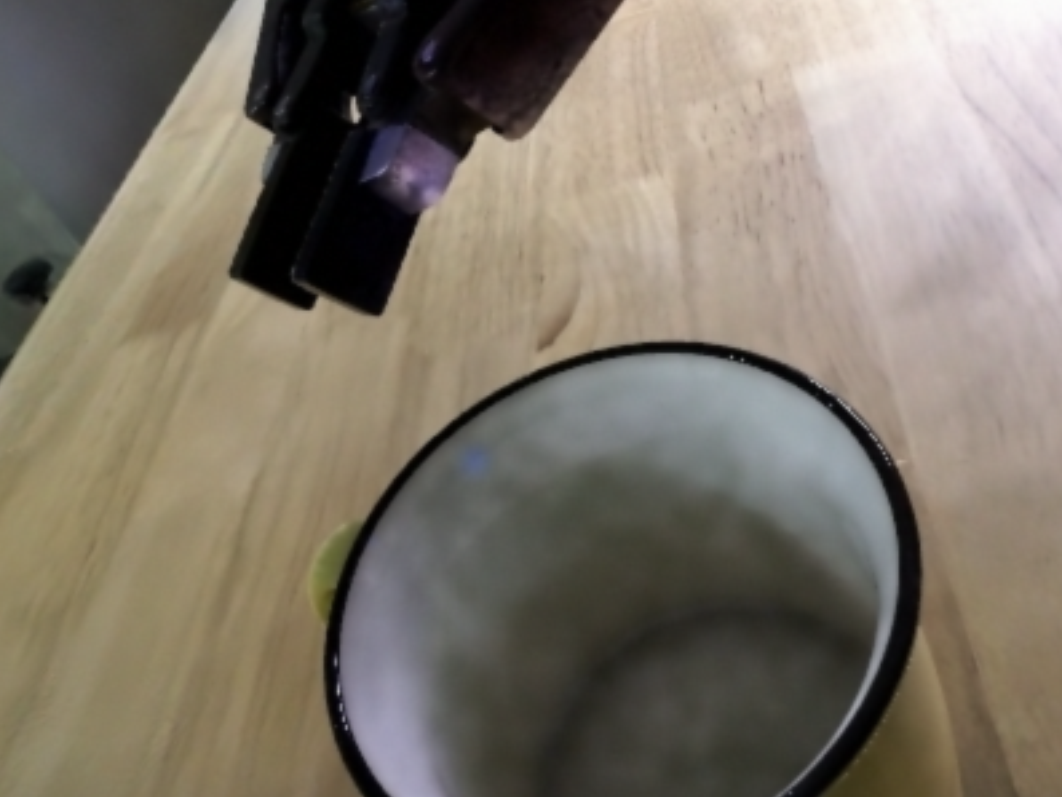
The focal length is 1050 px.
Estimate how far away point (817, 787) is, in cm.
12.7
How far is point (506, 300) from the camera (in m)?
0.375
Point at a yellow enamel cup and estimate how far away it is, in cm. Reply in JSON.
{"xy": [541, 629], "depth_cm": 22.4}
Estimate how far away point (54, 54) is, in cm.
172.3
